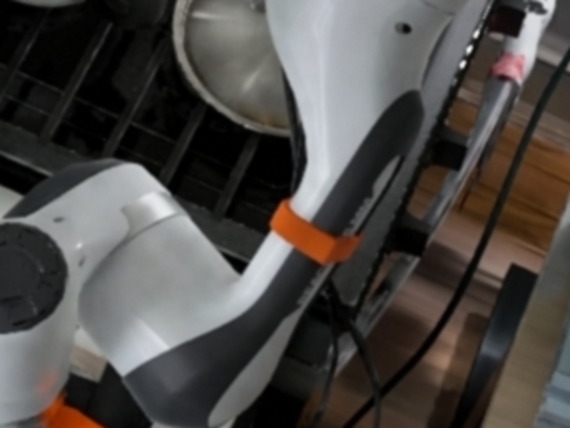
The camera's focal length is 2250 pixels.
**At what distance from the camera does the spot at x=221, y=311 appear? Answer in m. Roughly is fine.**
1.4

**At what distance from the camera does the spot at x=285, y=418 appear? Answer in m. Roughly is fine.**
2.0

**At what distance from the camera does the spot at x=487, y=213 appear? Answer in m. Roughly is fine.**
2.9

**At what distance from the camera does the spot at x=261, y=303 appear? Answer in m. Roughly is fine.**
1.3

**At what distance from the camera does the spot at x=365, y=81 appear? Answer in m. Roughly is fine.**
1.3

